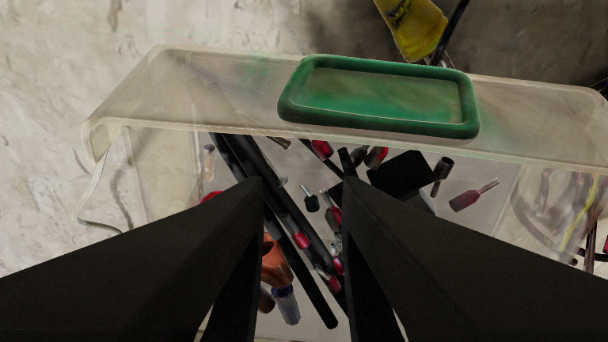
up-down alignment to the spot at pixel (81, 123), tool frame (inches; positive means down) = 1.9
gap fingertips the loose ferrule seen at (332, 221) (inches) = 1.6
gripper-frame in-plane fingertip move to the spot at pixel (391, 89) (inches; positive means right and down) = [0.8, -1.0]
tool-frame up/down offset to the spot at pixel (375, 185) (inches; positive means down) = 0.5
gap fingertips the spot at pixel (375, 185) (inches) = 1.5
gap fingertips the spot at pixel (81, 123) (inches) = 8.3
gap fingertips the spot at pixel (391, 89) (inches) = 1.3
